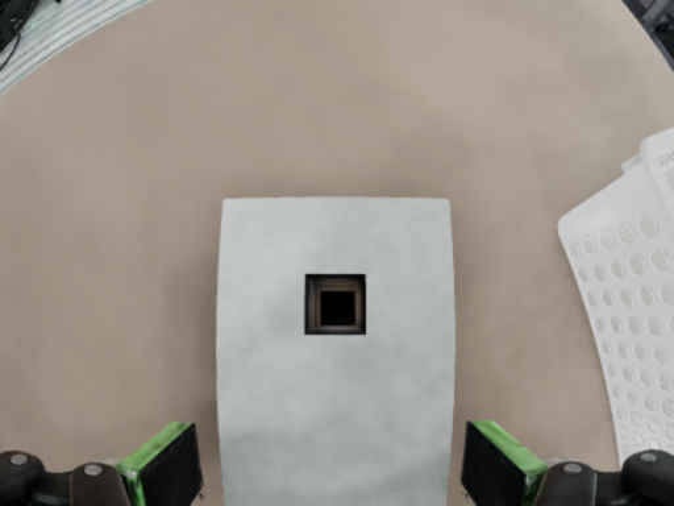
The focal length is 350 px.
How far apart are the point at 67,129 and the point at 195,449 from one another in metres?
0.188

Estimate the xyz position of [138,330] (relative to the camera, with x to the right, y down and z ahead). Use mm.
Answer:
(-88, 34, 135)

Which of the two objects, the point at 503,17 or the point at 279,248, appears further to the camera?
the point at 503,17

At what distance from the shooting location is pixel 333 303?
13.7 centimetres

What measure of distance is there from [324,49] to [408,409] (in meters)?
0.165

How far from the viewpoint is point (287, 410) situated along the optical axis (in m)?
0.087

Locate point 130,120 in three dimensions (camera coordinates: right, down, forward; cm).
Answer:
(-10.9, -7.0, 15.3)

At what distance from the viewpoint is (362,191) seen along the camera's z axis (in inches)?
5.69

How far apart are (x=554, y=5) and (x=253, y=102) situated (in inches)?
8.70

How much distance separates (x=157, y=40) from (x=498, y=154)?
7.94 inches

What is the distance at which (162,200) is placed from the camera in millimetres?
145

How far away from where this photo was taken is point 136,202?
14.5 cm

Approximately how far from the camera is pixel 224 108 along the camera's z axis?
0.153m

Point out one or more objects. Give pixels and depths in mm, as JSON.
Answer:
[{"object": "off-white rectangular block", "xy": [325, 436], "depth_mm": 86}]

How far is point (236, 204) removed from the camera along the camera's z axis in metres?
0.097

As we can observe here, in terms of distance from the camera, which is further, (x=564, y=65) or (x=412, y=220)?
(x=564, y=65)

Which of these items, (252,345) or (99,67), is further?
(99,67)

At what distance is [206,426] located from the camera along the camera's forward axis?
0.128 m
